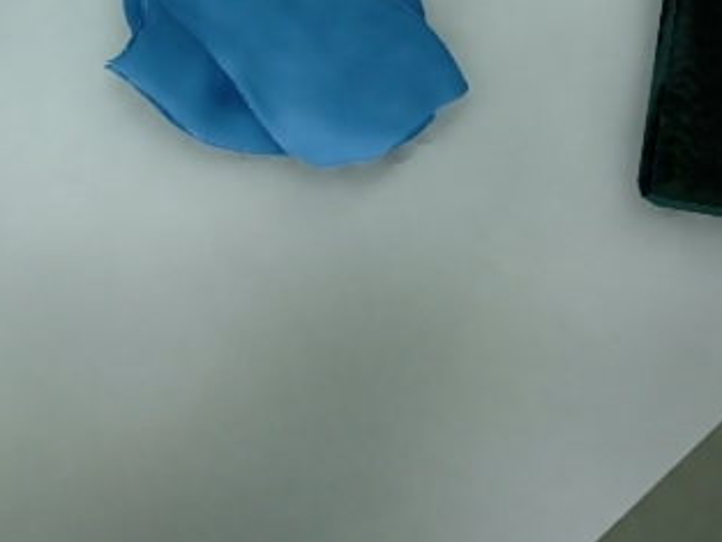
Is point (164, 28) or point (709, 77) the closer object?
point (164, 28)

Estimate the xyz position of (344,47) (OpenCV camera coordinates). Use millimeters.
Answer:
(-5, -74, 329)

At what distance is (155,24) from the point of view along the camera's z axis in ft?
1.058

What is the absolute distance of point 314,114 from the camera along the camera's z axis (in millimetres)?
329

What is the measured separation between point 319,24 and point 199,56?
0.134 ft

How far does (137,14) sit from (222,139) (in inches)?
2.07

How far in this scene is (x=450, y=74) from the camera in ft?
1.082

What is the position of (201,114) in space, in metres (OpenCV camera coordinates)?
(-0.053, -0.052, 0.331)

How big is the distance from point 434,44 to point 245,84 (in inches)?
2.54

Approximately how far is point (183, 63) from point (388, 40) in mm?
68

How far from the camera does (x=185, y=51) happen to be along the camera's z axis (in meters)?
0.326

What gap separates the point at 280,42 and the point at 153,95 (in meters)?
0.045

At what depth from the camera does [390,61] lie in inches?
12.99

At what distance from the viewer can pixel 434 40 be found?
0.333 meters

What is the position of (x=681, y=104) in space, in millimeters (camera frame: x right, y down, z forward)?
(113, -58, 345)

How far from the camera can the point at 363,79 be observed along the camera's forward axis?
0.329m

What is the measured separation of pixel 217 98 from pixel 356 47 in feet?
0.162

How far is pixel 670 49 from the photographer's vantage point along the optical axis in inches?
13.68

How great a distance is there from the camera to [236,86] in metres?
0.336
